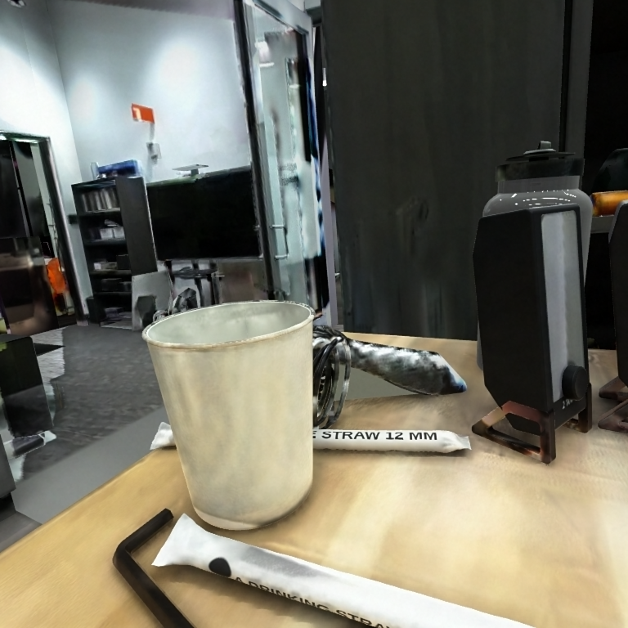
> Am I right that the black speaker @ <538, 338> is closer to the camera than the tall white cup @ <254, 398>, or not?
No
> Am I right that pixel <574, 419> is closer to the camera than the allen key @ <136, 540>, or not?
No
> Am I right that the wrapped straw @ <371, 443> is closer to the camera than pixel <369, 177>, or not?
Yes
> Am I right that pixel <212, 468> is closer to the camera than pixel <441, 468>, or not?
Yes
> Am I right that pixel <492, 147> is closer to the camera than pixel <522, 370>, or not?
No
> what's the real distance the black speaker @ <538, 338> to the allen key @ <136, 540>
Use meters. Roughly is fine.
~0.27 m
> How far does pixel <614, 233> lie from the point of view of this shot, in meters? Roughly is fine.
~0.28 m
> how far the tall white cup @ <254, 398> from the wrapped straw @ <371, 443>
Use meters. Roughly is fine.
~0.12 m
